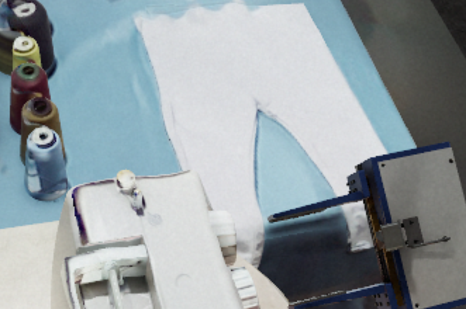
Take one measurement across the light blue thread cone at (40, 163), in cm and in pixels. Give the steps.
Real size ≈ 4.9 cm
Edges: (25, 163), (64, 163)
Apparent size = 64 − 25 = 39 px
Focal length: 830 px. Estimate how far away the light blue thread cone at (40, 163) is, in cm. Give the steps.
Depth = focal length × real size ÷ apparent size = 830 × 4.9 ÷ 39 = 104.3 cm
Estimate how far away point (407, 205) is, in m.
0.776
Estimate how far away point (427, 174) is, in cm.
78.5
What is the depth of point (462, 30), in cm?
251.2
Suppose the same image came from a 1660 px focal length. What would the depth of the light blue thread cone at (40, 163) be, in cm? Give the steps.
Depth = focal length × real size ÷ apparent size = 1660 × 4.9 ÷ 39 = 208.6 cm
